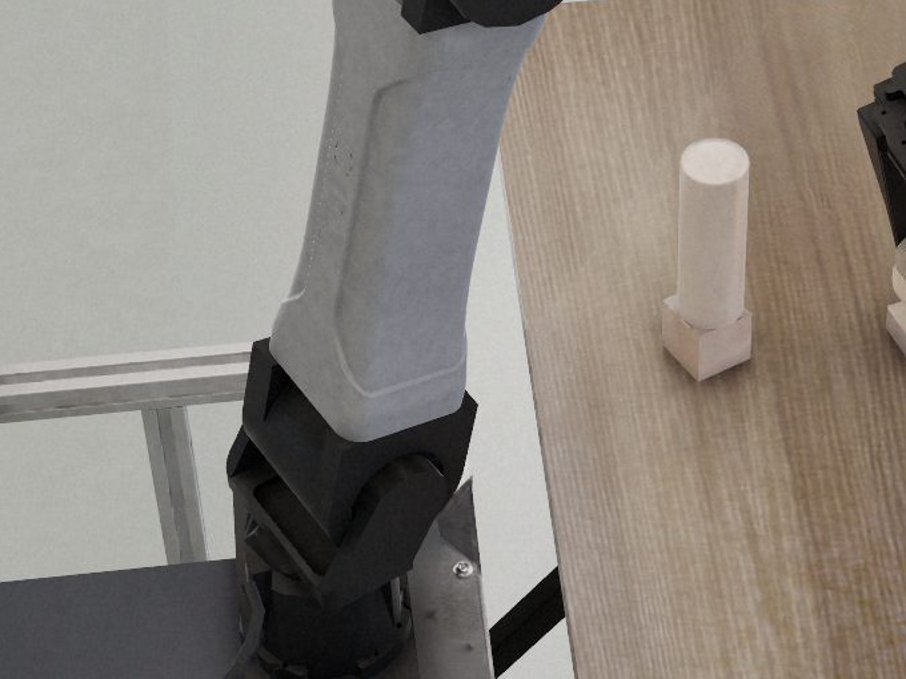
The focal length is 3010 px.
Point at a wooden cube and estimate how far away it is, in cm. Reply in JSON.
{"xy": [693, 353], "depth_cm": 137.2}
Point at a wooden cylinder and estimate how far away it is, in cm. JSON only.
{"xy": [713, 236], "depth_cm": 132.1}
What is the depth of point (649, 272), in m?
1.430
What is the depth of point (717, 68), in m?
1.527
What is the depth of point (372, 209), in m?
1.072
